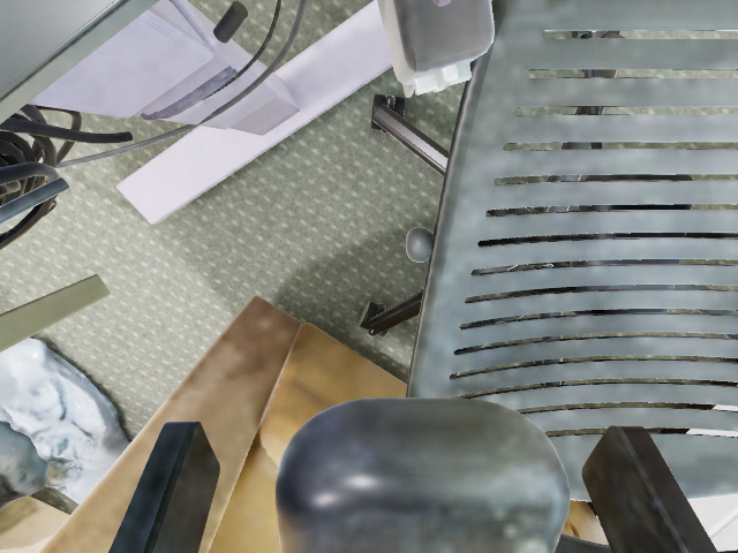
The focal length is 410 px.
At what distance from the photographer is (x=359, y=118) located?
2.471ft

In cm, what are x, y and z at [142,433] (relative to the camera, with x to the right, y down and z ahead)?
(-20.5, 14.2, 37.3)

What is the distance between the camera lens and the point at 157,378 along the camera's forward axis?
91.1cm

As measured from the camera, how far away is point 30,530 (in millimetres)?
949

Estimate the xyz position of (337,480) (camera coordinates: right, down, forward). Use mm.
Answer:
(-5, 33, 67)

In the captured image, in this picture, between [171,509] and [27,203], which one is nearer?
[171,509]

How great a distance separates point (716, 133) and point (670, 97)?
0.053 metres

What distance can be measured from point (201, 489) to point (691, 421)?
0.513 metres

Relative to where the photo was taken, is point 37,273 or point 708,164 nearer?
point 708,164

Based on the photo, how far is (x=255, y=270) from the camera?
83.8cm

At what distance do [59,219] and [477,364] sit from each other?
0.848 m

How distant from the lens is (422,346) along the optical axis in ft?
1.174

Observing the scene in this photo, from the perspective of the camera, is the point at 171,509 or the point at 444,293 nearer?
the point at 171,509

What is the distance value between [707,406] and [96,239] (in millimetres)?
1321

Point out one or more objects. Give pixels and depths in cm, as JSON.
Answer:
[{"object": "cord", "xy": [10, 213], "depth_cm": 15.2}]

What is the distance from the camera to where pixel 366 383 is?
2.231 ft

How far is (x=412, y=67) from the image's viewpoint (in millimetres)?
101

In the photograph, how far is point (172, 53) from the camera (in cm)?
23.9
